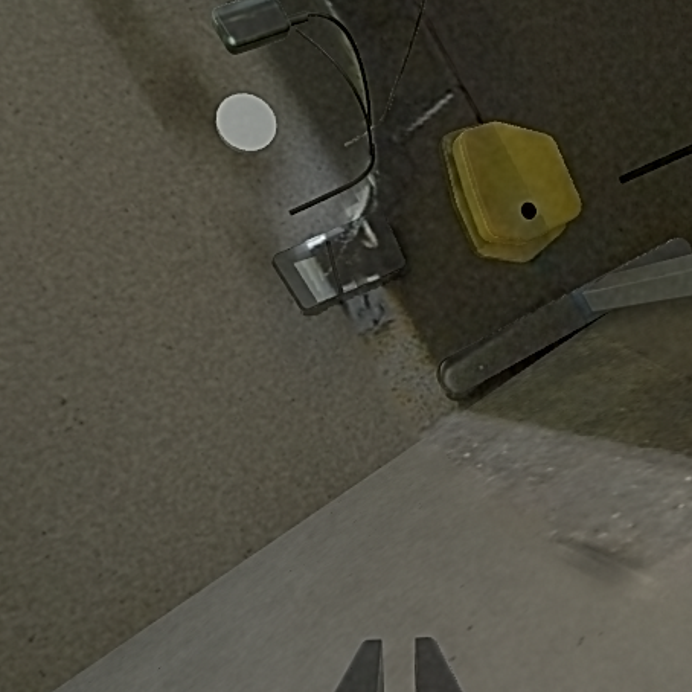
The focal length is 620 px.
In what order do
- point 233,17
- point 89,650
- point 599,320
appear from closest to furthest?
point 233,17, point 89,650, point 599,320

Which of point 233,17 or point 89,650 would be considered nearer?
point 233,17

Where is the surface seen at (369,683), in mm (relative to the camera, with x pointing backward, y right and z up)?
(-84, 4, -46)

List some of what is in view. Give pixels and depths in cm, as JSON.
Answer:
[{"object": "yellow block", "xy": [488, 165], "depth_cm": 113.2}]

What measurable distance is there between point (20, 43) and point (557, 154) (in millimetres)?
928

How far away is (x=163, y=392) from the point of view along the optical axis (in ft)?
3.505

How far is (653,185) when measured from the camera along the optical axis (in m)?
1.301

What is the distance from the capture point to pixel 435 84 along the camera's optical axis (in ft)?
3.929

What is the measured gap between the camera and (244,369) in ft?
3.598

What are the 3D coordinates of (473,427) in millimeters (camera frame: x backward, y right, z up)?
(-1052, 231, -142)

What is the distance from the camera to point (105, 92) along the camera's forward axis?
107.2cm

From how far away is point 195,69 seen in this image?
1.103 meters

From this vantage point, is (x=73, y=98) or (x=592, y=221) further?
(x=592, y=221)

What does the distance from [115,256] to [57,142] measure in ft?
0.643

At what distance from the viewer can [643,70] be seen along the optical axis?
4.296ft

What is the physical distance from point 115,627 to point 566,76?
1333mm

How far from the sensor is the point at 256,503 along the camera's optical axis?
1.090m

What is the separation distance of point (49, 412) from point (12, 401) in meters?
0.052
